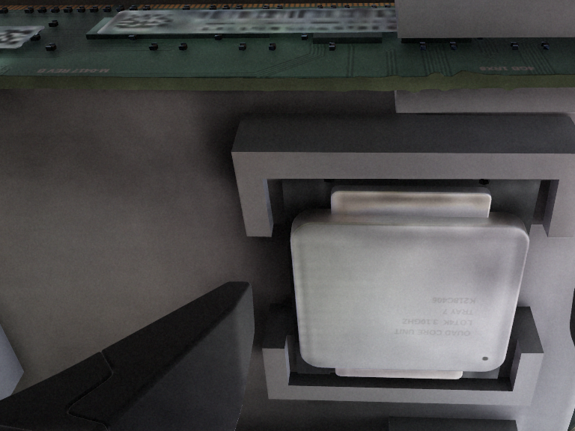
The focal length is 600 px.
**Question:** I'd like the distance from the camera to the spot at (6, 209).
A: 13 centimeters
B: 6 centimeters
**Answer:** A

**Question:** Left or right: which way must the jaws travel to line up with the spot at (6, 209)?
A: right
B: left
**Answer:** B

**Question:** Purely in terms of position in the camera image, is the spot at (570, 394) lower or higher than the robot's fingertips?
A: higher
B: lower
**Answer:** B

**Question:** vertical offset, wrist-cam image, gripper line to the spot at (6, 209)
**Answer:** Up: 1 centimeter

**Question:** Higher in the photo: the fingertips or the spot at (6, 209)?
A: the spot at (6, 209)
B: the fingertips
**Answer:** A

